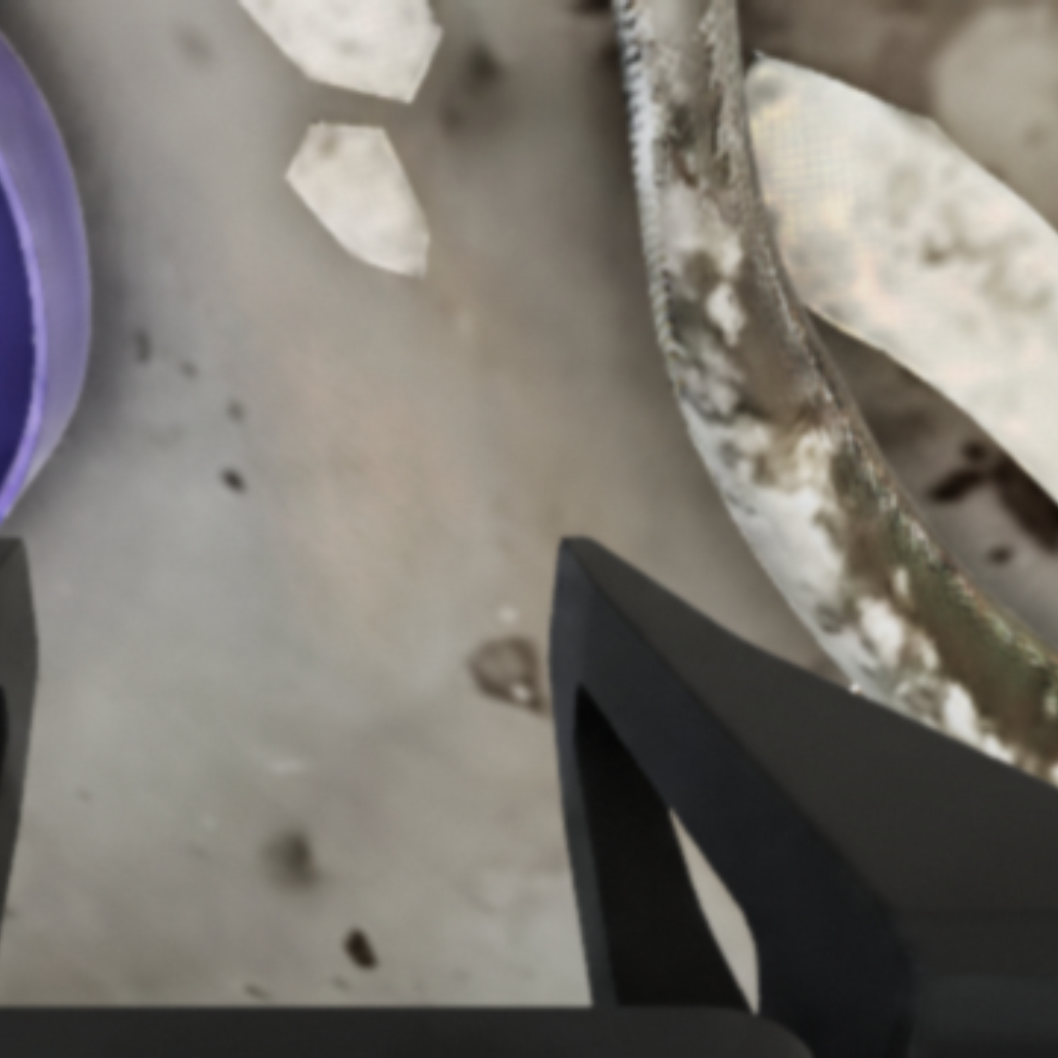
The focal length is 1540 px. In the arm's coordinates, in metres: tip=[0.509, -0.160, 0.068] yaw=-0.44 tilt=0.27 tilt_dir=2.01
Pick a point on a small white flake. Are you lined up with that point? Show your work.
Small white flake: pixel (383, 198)
Where the gripper would land: (428, 326)
Offset right in the picture ≈ -0.007 m
Offset up in the picture ≈ 0.019 m
Picture right, in the arm's axes = (cos(yaw), sin(yaw)) = (cos(-0.44), sin(-0.44)) = (0.905, -0.426)
Picture up, in the arm's axes = (-sin(yaw), cos(yaw)) = (0.426, 0.905)
Move = offset right · picture right + offset up · picture up = -0.007 · (0.905, -0.426) + 0.019 · (0.426, 0.905) = (0.002, 0.020) m
Target = tip + move = (0.509, -0.160) + (0.002, 0.020) = (0.511, -0.140) m
Distance to move = √(0.002² + 0.020²) = 0.02010 m
Lined up (within 0.02 m)? 0.02010 ≥ 0.02, so no
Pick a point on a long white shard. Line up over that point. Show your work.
Long white shard: pixel (924, 245)
Where the gripper would land: (428, 326)
Offset right in the picture ≈ 0.064 m
Offset up in the picture ≈ 0.017 m
Picture right, in the arm's axes = (cos(yaw), sin(yaw)) = (cos(-0.44), sin(-0.44)) = (0.905, -0.426)
Picture up, in the arm's axes = (-sin(yaw), cos(yaw)) = (0.426, 0.905)
Move = offset right · picture right + offset up · picture up = 0.064 · (0.905, -0.426) + 0.017 · (0.426, 0.905) = (0.065, -0.012) m
Target = tip + move = (0.509, -0.160) + (0.065, -0.012) = (0.574, -0.172) m
Distance to move = √(0.065² + (-0.012)²) = 0.066 m
Lined up before moving (within 0.02 m)? 0.066 ≥ 0.02, so no
